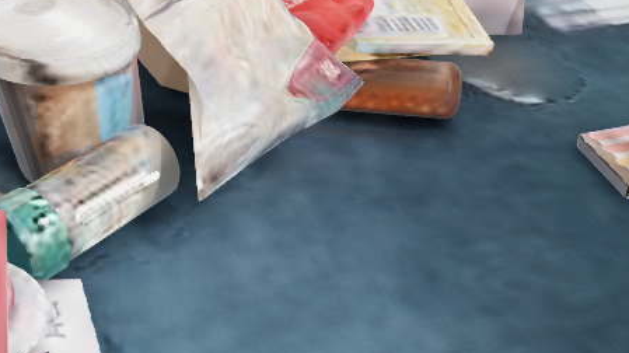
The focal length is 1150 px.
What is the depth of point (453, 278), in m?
0.508
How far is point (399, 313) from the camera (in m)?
0.488
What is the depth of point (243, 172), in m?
0.570
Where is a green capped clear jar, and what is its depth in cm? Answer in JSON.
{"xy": [104, 192], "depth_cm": 49.7}
